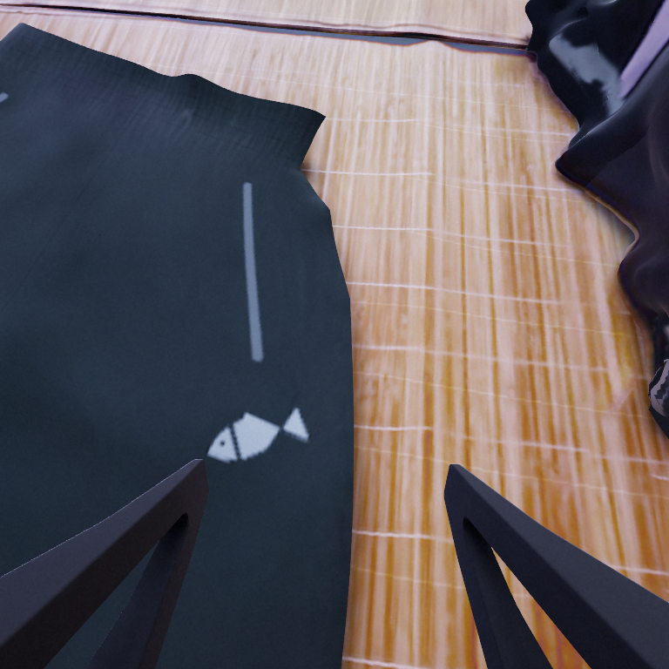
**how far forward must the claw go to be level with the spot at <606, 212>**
20.6 cm

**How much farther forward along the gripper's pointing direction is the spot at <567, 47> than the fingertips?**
27.8 cm

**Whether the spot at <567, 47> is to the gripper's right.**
yep

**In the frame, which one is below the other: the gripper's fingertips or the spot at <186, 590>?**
the spot at <186, 590>

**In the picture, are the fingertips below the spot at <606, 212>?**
yep

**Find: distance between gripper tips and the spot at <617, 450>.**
21.4 cm

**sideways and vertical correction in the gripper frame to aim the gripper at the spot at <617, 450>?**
right: 18.4 cm and down: 6.7 cm

